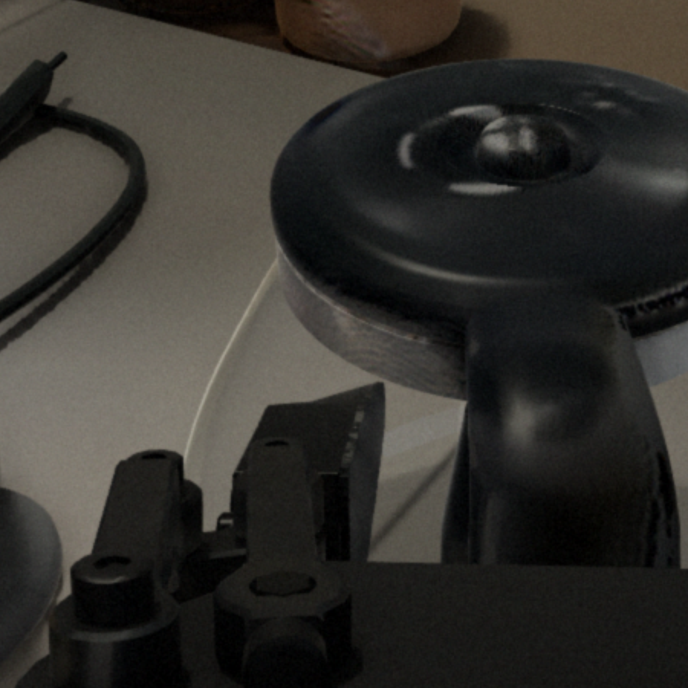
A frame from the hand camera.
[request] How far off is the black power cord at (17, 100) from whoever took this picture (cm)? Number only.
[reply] 56.7
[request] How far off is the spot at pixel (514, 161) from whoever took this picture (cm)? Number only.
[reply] 27.5
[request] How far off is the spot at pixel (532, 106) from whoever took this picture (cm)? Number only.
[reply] 29.4
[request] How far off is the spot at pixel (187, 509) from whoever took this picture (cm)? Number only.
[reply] 16.4
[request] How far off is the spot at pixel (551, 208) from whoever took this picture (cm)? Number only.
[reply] 26.4
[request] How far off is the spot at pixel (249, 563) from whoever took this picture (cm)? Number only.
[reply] 13.0
